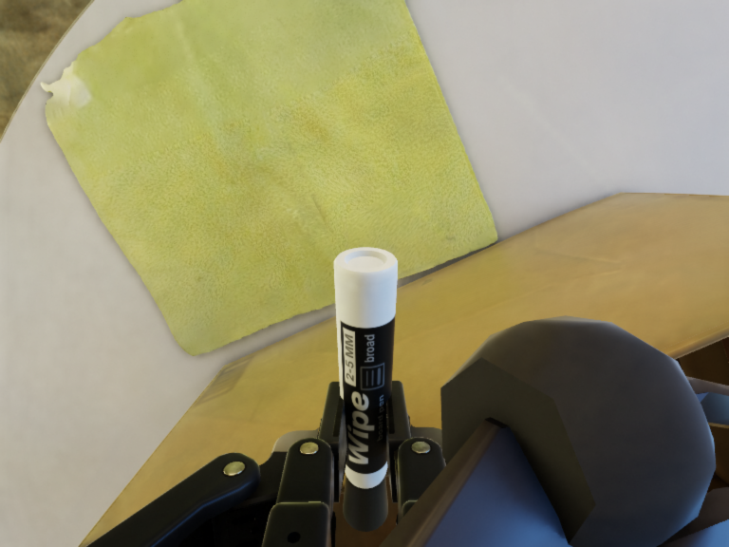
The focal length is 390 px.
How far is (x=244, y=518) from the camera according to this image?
93 mm

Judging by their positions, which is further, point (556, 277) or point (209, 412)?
point (209, 412)

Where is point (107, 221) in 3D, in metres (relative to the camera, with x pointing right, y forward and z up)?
(-0.264, 0.404, 0.053)

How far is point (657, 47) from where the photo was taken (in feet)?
1.219

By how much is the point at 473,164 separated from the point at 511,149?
4.0 cm

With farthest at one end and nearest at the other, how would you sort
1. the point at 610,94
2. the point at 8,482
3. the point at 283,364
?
the point at 8,482 → the point at 610,94 → the point at 283,364

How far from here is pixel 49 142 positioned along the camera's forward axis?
1.285 ft

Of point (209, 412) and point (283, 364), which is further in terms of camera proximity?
point (283, 364)

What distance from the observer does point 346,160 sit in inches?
15.37

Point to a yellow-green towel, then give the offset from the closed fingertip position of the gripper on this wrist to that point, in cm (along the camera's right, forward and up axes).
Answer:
(245, 217), offset (-12.3, 25.5, 10.6)

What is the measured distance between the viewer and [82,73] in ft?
1.228

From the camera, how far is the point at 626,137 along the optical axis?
389 mm

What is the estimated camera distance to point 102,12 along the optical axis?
367 millimetres

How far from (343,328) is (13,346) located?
1.659ft

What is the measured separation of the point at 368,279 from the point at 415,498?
0.172 ft

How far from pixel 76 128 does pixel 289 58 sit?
0.721 ft

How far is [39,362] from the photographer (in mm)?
443

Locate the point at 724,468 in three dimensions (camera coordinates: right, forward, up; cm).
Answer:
(40.2, 43.9, -21.7)
